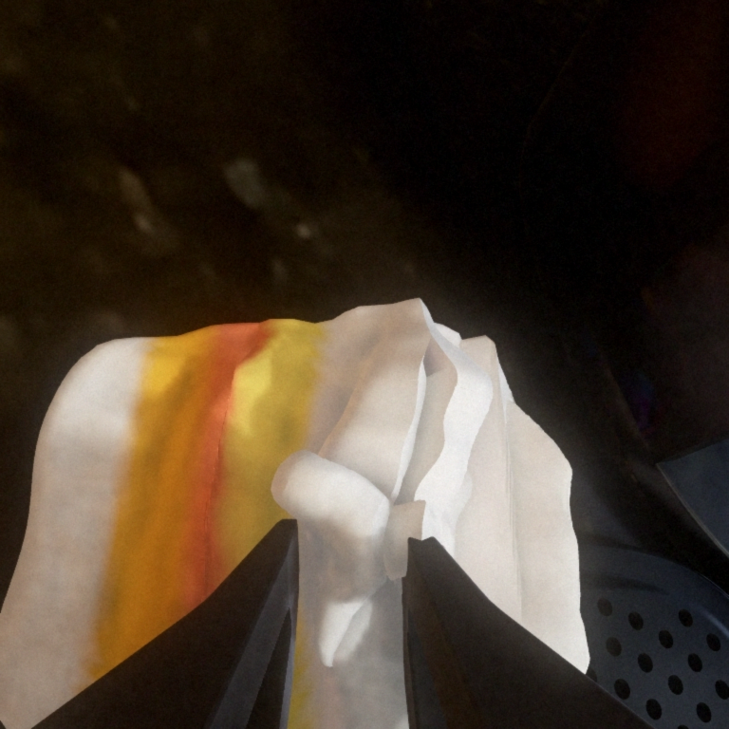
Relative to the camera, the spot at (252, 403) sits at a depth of 5.4 inches.
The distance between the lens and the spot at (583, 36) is 8.3 inches.
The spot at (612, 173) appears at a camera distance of 7.0 inches.
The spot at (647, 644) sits 6.5 inches from the camera.
